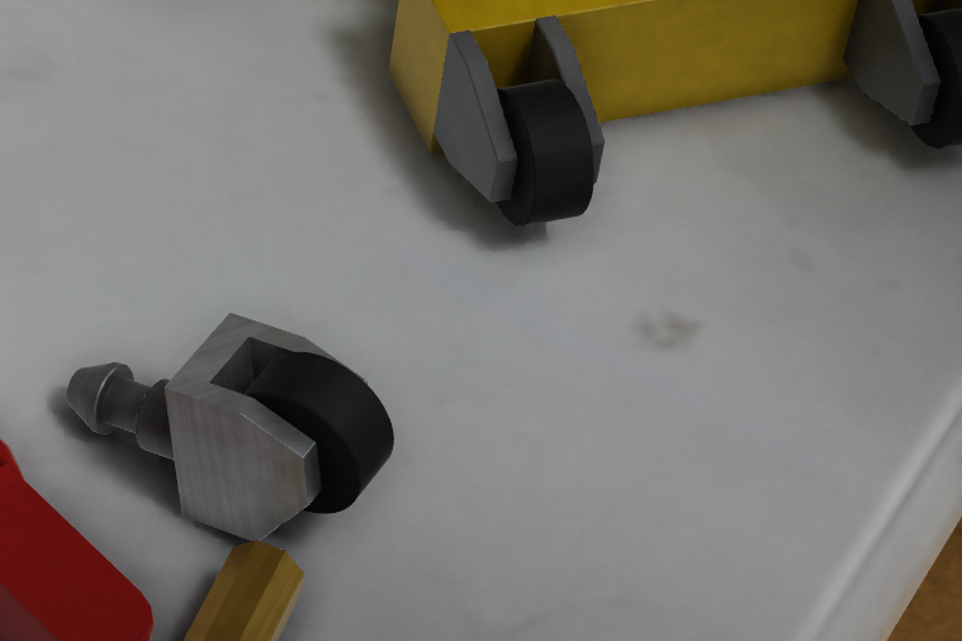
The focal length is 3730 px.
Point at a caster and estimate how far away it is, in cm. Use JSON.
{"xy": [247, 438], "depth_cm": 57.7}
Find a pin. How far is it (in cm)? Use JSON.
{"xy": [246, 608], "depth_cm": 57.0}
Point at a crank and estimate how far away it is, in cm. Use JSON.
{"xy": [102, 617], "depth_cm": 56.2}
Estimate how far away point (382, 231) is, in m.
0.649
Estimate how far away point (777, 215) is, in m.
0.658
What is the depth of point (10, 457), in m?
0.584
